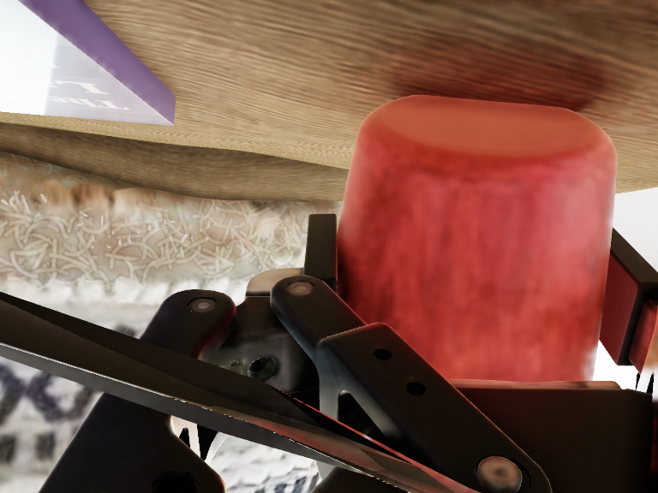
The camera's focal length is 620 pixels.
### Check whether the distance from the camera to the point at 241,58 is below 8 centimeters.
no

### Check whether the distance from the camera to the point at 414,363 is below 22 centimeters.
yes

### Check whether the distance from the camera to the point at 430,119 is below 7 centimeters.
no

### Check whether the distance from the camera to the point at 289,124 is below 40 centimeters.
yes

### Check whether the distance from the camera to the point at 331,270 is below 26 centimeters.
yes

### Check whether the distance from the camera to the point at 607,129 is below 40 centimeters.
yes

